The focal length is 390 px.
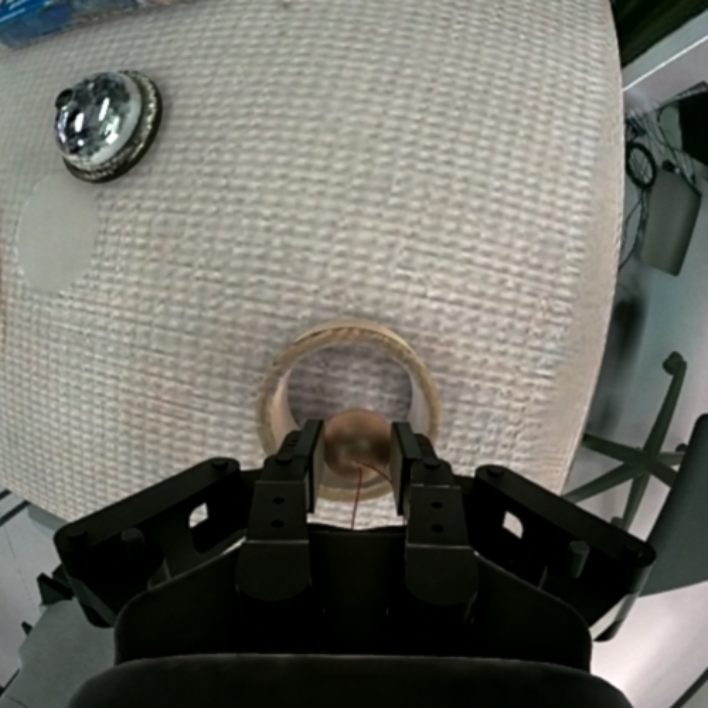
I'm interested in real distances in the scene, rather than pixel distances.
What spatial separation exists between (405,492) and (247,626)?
75 mm

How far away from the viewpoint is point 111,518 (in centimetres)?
7.1

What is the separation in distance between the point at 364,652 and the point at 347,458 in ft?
0.33

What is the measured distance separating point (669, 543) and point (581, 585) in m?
0.84

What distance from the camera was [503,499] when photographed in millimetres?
92

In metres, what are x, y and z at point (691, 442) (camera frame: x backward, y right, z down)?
(-0.548, 0.664, 0.179)

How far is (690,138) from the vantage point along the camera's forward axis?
741mm

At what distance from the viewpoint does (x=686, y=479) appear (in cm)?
53.9

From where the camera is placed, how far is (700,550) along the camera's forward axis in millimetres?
556

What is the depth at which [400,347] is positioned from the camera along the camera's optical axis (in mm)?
179

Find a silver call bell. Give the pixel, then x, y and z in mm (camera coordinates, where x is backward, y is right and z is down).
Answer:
(89, 136), at (-168, -158, -128)

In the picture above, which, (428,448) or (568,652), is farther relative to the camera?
(428,448)

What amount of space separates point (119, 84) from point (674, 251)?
53.04 inches

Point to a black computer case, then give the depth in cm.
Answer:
(694, 119), 72.7 cm

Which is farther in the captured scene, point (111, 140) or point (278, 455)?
point (111, 140)

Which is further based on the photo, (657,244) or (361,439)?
(657,244)

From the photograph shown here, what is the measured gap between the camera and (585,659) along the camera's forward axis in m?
0.04

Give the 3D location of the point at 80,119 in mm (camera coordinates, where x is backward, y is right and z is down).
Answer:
(-160, -163, -138)

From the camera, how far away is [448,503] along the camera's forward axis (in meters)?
0.08
